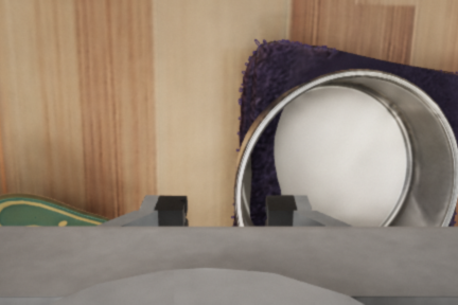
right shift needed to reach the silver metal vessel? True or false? true
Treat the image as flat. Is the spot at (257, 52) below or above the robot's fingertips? Above.
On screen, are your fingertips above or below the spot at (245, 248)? Above.
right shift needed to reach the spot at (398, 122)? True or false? true
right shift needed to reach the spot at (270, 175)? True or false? true
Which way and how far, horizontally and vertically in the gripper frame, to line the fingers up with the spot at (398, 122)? Right 77 mm, up 20 mm.
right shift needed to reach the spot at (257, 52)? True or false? true
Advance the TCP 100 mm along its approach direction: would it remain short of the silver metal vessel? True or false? false
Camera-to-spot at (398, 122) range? Roughly 257 mm.
